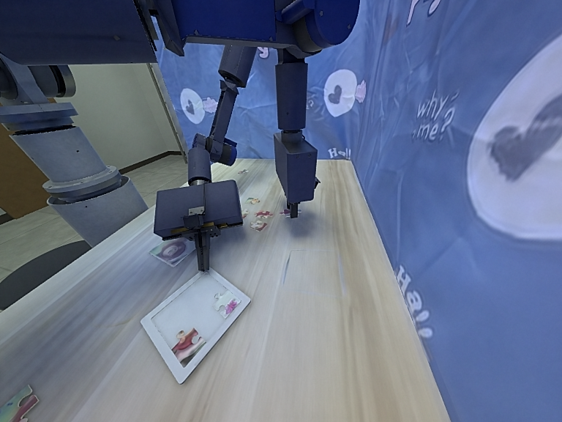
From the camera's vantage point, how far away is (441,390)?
0.555ft

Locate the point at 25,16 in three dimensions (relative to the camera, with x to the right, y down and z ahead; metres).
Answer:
(-0.159, -0.121, 0.105)

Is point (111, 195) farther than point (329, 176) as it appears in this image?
No

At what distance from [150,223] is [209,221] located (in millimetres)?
238

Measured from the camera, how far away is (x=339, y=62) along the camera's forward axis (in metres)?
0.538

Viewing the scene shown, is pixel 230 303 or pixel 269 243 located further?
pixel 269 243

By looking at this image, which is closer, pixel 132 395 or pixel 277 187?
pixel 132 395

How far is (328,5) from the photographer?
0.499 feet

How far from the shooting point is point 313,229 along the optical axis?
0.374 meters

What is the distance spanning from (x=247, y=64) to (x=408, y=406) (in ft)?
1.914

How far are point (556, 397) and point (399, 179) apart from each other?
0.261m

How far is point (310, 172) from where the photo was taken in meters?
0.259

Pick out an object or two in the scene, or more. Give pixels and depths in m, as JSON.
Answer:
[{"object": "white puzzle board", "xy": [161, 324], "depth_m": 0.232}]

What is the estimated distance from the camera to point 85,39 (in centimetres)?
12.2

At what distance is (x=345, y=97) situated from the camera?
584 mm

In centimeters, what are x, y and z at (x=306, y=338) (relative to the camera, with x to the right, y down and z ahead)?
(3.2, 15.9, 21.2)

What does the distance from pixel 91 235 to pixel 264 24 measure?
1.925ft

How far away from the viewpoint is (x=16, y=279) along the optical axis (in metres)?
0.647
